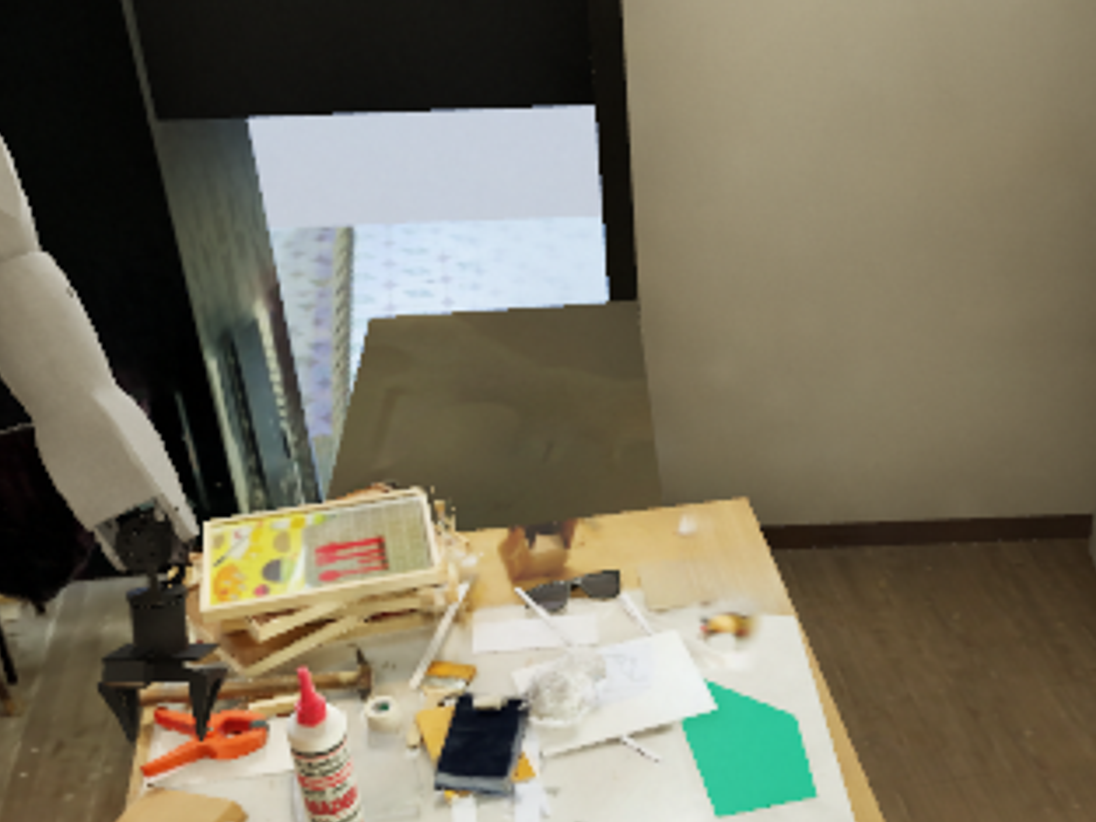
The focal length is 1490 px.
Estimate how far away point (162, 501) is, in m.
1.557
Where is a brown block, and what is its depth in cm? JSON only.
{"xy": [162, 813], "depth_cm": 172.3}
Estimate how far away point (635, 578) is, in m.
2.118
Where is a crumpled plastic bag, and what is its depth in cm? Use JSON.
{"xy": [569, 697], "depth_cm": 186.4}
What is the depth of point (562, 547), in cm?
219.1
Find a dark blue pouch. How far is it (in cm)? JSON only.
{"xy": [484, 757], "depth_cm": 179.0}
